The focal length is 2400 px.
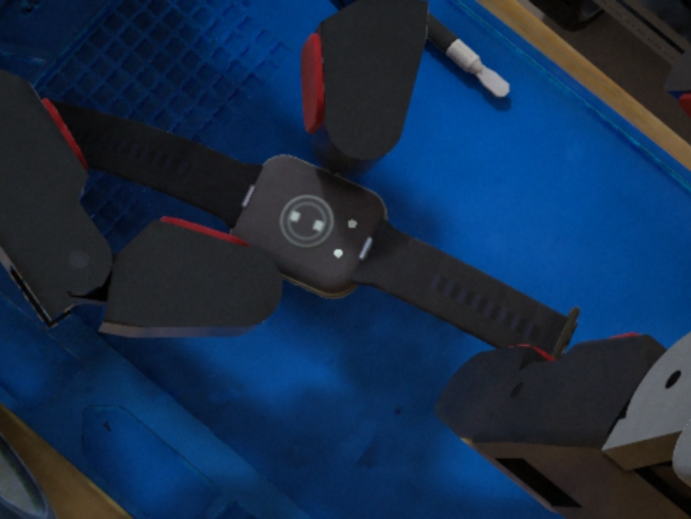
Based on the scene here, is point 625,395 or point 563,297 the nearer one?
point 625,395

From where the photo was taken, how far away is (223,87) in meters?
0.887

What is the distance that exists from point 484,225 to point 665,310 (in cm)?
7.2

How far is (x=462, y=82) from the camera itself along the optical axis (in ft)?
2.902

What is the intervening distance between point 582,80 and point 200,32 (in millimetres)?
142

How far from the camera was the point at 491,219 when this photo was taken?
0.871 m

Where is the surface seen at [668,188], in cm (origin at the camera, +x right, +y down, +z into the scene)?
(11.7, -2.6, 87.2)

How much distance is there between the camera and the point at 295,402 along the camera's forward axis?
0.854 meters

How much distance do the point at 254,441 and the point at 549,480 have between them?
0.171 meters

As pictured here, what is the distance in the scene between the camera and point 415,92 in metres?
0.884

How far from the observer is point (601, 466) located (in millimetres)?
635

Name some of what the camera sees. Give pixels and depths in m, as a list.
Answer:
- black strap (173, 156): 0.805 m

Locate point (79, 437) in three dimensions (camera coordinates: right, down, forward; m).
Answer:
(-0.094, 0.063, 0.851)

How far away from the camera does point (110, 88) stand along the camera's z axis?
0.887 metres

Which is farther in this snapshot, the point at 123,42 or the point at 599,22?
the point at 599,22

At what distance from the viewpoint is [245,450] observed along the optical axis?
850 millimetres

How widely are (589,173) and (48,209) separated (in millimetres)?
219

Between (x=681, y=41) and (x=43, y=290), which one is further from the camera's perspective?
(x=681, y=41)
